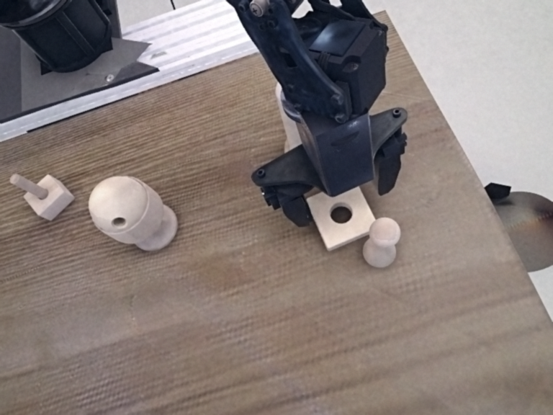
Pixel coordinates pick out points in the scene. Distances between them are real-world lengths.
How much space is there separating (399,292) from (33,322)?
0.30 m

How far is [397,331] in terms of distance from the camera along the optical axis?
28.8 centimetres

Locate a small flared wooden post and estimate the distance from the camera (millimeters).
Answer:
(378, 241), 256 millimeters

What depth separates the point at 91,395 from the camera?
12.18 inches

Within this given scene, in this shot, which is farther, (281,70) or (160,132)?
(160,132)

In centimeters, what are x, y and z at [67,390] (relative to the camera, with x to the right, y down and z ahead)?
(-16.5, 14.4, 31.4)

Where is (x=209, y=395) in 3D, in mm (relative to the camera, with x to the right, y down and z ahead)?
(-49, 139, 295)

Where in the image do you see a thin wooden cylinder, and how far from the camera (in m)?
(18, 180), 0.329 m

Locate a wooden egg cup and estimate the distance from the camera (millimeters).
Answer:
(161,233), 338 millimeters

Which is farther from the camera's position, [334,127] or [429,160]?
[429,160]

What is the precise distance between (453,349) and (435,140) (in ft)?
0.54

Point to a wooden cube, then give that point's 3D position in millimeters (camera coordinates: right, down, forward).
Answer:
(55,201), at (-199, -5, 358)

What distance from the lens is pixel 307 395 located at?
0.28 meters

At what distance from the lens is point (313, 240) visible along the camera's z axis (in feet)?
1.06

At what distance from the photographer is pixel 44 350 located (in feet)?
1.08

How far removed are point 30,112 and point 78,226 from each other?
165mm

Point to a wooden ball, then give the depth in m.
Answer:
(110, 214), 0.278 m

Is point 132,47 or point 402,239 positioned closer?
point 402,239

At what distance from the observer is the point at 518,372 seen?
267 mm

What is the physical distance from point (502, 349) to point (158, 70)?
400 mm

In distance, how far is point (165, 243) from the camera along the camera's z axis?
0.34 metres

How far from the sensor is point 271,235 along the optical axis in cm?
33.0
